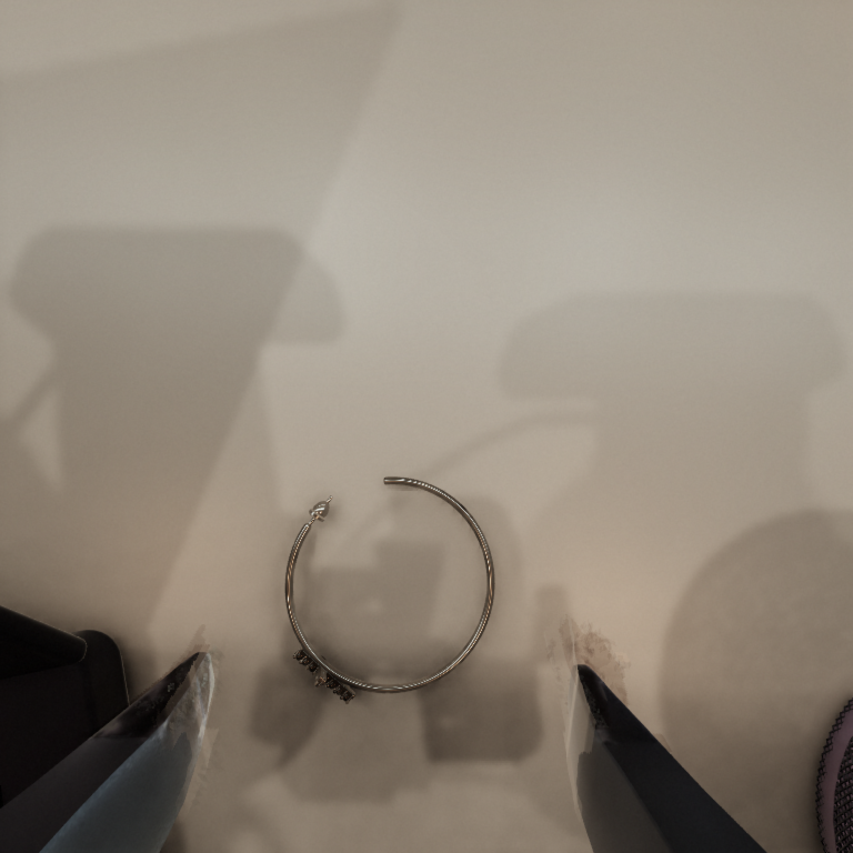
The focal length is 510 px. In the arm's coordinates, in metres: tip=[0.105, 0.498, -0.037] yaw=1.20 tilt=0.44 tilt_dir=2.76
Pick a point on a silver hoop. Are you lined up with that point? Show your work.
Silver hoop: pixel (333, 676)
Where the gripper would land: (394, 628)
Gap right in the image ≈ -0.014 m
Gap up in the image ≈ -0.010 m
Image right, in the arm's axes = (cos(yaw), sin(yaw)) = (cos(1.20), sin(1.20)) = (0.362, 0.932)
Image up, in the arm's axes = (-sin(yaw), cos(yaw)) = (-0.932, 0.362)
Move = gap right · image right + gap up · image up = -0.014 · (0.362, 0.932) + (-0.010) · (-0.932, 0.362) = (0.004, -0.017) m
New position = tip + move = (0.105, 0.498) + (0.004, -0.017) = (0.109, 0.481) m
Length of the move = √(0.004² + (-0.017)²) = 0.017 m
Lined up (within 0.02 m)? 0.017 < 0.02, so yes
